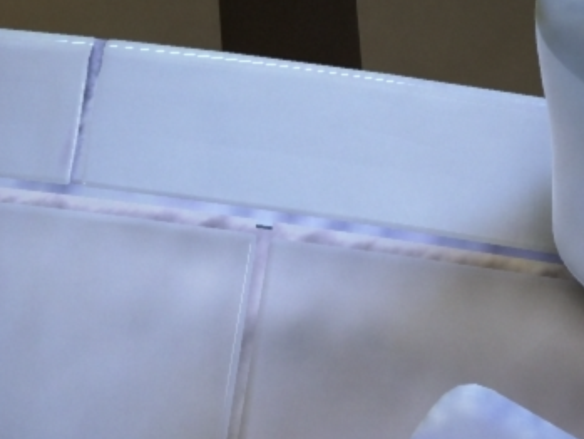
Depth of pixel (59, 332) from the viewer?
80.8 centimetres

Estimate how far from the lens pixel (101, 86) is.
82.7 centimetres

i need the depth for pixel (271, 104)
82.2 centimetres

What's the length of the vector from pixel (285, 76) to pixel (526, 314)?
8.3 centimetres

Tell me the distance between pixel (271, 104) and pixel (59, 332).
7.5 centimetres

Along the viewing direction, how far away is pixel (116, 233)?
81.5 centimetres

What distance is pixel (410, 201) from the camera at?
81.2 centimetres

